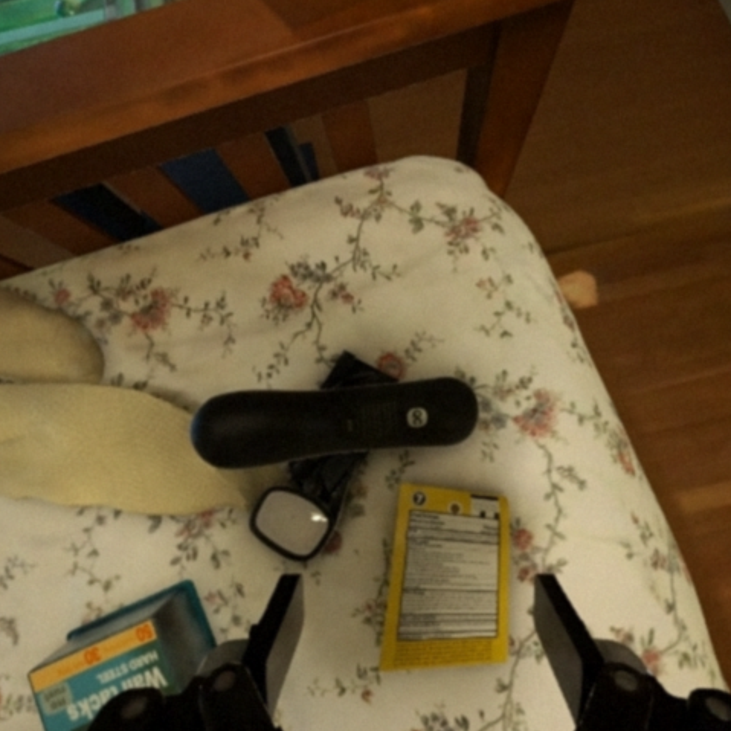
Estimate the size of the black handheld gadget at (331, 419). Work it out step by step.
True span ≈ 18.8 cm
Edges: (189, 436), (478, 403)
Span in pixels = √((478 - 189)² + (436 - 403)²) = 291 px
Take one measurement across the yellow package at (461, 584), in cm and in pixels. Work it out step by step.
True span ≈ 7.9 cm
Edges: (390, 577), (507, 590)
Span in pixels = √((507 - 390)² + (590 - 577)²) = 118 px
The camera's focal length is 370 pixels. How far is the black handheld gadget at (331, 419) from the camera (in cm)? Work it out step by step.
Depth = focal length × true span / span in pixels = 370 × 18.8 / 291 = 23.9 cm
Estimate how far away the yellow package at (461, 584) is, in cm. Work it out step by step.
Depth = focal length × true span / span in pixels = 370 × 7.9 / 118 = 24.8 cm
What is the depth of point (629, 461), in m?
0.313
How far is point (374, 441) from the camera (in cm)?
25.4
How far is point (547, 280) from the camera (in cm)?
34.7
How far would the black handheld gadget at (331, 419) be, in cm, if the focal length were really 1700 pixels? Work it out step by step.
Depth = focal length × true span / span in pixels = 1700 × 18.8 / 291 = 109.8 cm
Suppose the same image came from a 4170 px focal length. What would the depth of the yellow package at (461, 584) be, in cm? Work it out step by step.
Depth = focal length × true span / span in pixels = 4170 × 7.9 / 118 = 279.2 cm
